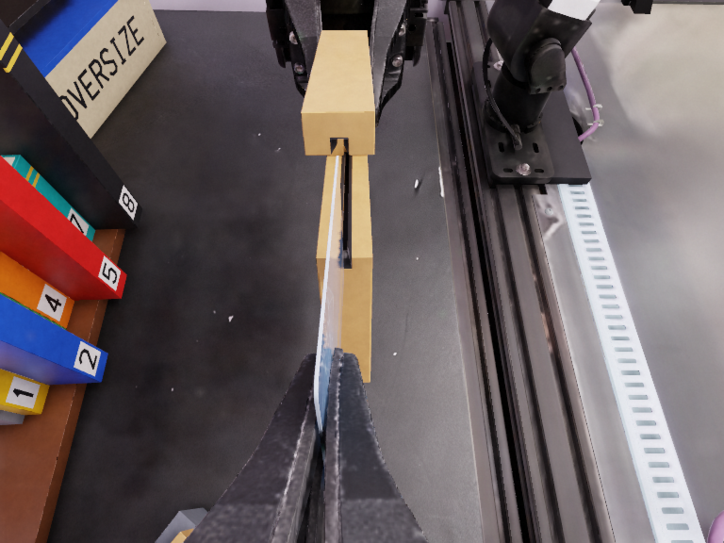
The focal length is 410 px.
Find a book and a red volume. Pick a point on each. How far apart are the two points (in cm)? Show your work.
Book: pixel (25, 388), depth ≈ 32.5 cm
Red volume: pixel (97, 278), depth ≈ 35.4 cm
Difference in the image plane ≈ 9.5 cm
Depth difference = 35.4 − 32.5 = 2.9 cm
Total distance = √(difference in the image plane² + depth difference²) = √(9.5² + 2.9²) = 9.9 cm
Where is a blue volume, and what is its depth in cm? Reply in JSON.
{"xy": [47, 351], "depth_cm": 29.1}
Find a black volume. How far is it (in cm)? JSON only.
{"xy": [38, 140], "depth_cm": 31.8}
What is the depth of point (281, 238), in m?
0.444
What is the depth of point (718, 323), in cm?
40.5
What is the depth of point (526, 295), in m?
0.417
